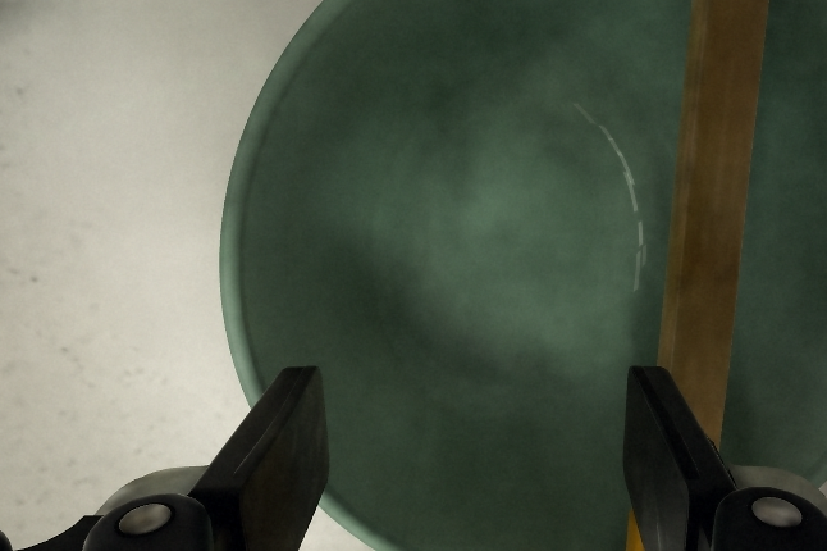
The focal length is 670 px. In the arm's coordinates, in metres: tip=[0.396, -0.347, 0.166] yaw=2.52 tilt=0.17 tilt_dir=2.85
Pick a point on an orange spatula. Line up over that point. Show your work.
Orange spatula: pixel (686, 305)
Spot straight below the gripper: (433, 268)
Error right in the picture: about 0.050 m
Error up in the picture: about 0.010 m (measured in the arm's xy plane; from this camera angle, the point appears below the landing spot)
Picture right, in the arm's axes = (cos(yaw), sin(yaw)) = (cos(2.52), sin(2.52)) = (-0.813, 0.582)
Picture up, in the arm's axes = (-sin(yaw), cos(yaw)) = (-0.582, -0.813)
Move = error right * picture right + error up * picture up = 0.050 * (-0.813, 0.582) + 0.010 * (-0.582, -0.813) = (-0.046, 0.021) m
Target = tip + move = (0.396, -0.347) + (-0.046, 0.021) = (0.350, -0.326) m
Length of the move = sqrt((-0.046)^2 + 0.021^2) = 0.051 m
Lined up before the move (within 0.02 m)? 0.051 >= 0.02, so no
